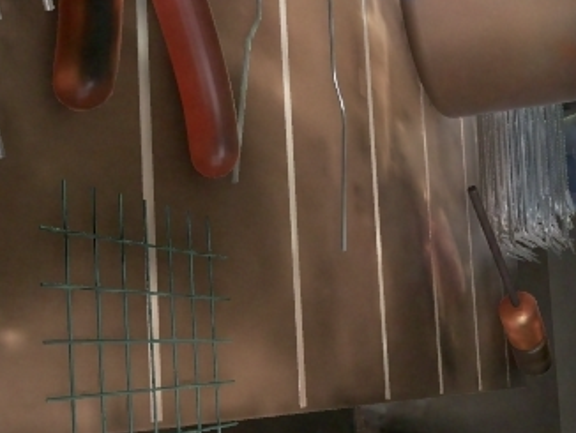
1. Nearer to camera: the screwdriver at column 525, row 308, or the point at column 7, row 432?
the point at column 7, row 432
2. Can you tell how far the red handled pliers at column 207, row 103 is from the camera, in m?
0.262m
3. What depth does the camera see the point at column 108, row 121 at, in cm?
23.3cm
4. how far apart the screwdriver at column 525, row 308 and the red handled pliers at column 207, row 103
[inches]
17.0in
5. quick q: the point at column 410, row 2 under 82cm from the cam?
yes
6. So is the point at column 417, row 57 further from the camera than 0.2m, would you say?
yes
